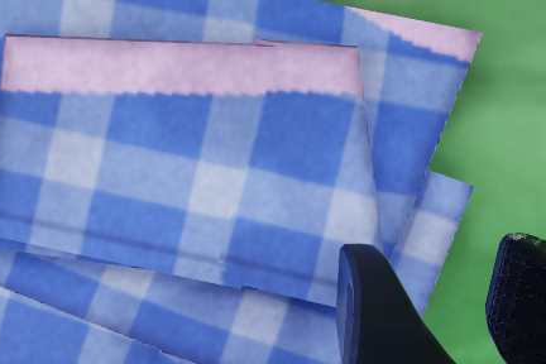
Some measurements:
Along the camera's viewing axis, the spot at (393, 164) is 16.4 centimetres out.
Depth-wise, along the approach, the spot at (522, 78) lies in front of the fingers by 7.0 centimetres.
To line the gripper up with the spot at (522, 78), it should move 5.1 centimetres right and 2.4 centimetres up.
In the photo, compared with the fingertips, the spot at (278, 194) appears higher.
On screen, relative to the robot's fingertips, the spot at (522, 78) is higher.
